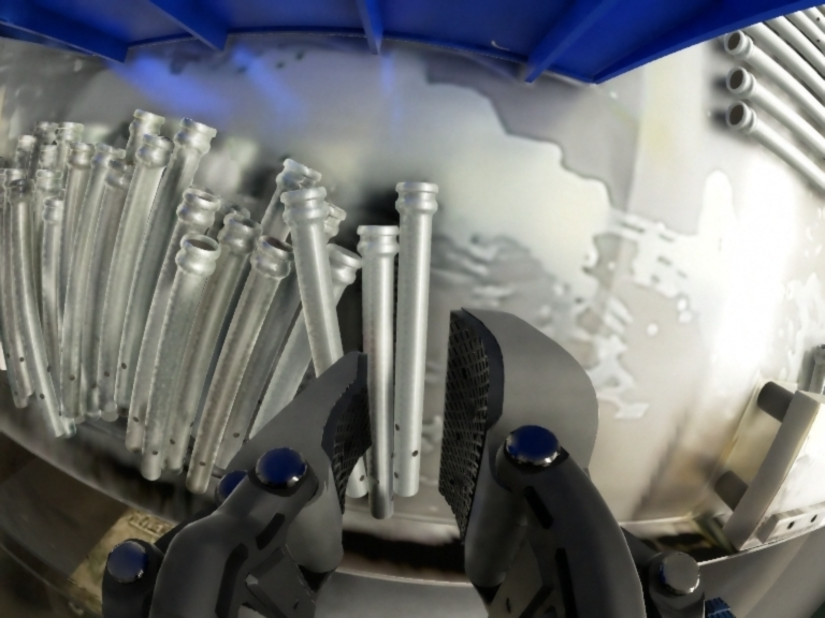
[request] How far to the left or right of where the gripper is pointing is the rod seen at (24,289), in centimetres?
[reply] 17.8 centimeters to the left
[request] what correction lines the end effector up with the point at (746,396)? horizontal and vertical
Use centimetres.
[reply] 19.0 centimeters to the right; 5.4 centimeters down
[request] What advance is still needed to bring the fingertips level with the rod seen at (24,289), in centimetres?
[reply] 1.8 centimeters
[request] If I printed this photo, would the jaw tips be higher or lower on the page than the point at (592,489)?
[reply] higher
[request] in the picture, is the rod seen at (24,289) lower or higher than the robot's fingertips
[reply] higher
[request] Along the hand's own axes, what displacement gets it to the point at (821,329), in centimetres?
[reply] 26.5 centimeters to the right; 1.8 centimeters down; 3.7 centimeters forward
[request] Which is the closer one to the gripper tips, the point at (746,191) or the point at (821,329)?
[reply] the point at (746,191)
